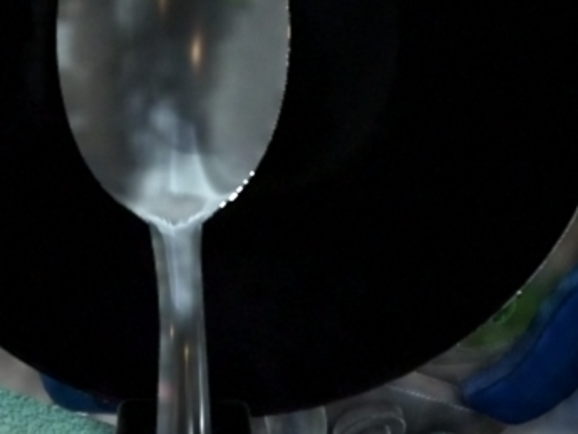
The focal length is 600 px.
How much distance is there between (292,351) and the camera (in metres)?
0.18

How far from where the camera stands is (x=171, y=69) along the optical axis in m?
0.08

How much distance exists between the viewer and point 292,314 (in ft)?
0.61

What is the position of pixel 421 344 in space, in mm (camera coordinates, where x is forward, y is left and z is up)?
(170, -39, -36)

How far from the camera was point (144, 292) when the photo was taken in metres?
0.18

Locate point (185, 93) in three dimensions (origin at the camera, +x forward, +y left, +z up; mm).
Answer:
(83, 14, 18)

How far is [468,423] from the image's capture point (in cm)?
32.2

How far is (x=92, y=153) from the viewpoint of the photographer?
0.241 feet

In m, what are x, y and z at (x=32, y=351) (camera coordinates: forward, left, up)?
(0.141, 0.064, -0.035)

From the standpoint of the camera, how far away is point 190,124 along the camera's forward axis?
83 mm

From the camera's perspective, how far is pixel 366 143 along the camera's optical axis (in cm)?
19.3

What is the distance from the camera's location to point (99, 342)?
16.0cm

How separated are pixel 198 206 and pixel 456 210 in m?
0.12
